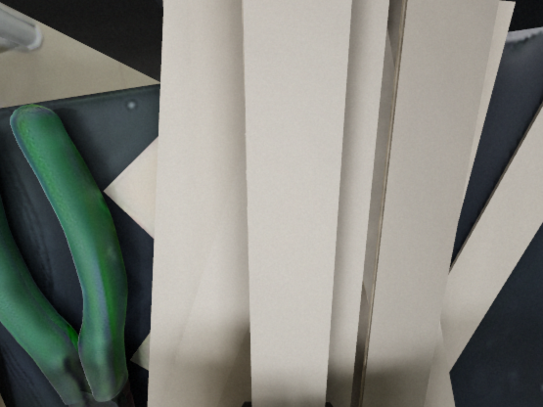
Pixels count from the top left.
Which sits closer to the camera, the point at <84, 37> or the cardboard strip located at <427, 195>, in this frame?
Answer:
cardboard strip located at <427, 195>
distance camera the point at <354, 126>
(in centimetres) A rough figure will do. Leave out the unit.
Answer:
8
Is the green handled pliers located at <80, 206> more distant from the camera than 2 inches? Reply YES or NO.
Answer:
YES.
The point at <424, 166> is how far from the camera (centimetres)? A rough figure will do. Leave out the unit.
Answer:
8
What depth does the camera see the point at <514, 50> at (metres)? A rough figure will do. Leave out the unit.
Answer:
0.09
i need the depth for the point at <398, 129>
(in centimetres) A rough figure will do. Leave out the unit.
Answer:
8
